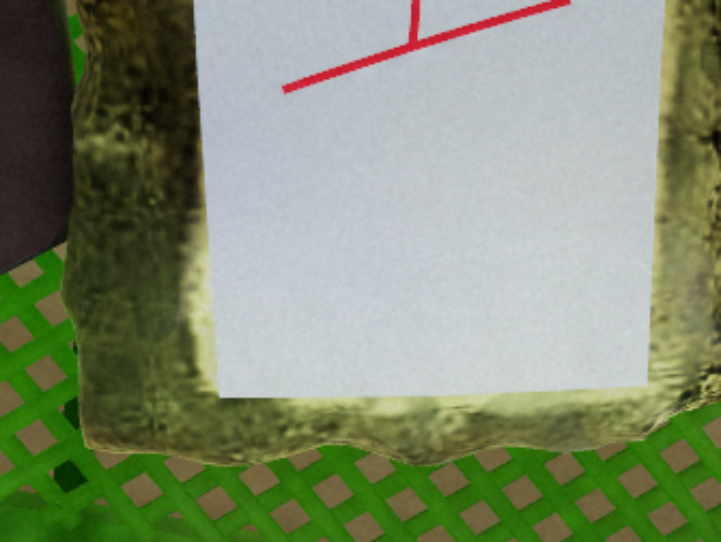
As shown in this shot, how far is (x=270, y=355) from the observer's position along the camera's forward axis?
0.133 m

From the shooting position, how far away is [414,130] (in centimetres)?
12.8

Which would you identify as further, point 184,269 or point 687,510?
point 687,510

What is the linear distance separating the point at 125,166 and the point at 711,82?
6.6 centimetres

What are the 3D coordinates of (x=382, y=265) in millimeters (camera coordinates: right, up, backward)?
(2, 1, -131)

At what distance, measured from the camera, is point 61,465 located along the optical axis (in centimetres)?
19.1

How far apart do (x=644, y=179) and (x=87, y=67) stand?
0.210ft

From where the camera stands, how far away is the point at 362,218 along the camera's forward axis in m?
0.130

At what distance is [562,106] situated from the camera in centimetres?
12.7

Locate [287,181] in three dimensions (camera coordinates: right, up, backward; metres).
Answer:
(-0.008, 0.010, -0.129)

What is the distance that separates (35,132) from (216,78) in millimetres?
20

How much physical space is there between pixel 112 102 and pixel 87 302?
0.024m

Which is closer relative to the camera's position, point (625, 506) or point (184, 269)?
point (184, 269)

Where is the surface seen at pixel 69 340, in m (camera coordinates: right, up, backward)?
(-0.047, -0.011, -0.188)

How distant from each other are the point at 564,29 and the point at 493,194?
0.063 ft

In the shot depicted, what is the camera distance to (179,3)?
0.411ft

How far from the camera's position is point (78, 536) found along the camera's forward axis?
0.616 feet

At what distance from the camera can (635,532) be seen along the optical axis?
0.616ft

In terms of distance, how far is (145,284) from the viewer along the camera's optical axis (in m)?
0.133

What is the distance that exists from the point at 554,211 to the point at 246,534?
90mm

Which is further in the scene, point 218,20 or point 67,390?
point 67,390
